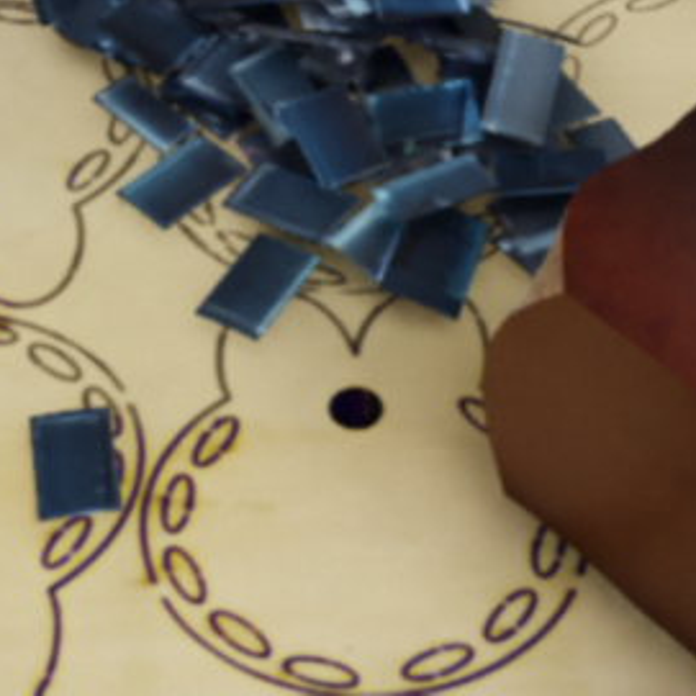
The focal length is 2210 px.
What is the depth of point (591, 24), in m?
0.500
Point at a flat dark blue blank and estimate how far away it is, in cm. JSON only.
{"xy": [330, 147], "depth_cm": 46.4}
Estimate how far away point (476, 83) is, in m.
0.487
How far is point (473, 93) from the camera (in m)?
0.475
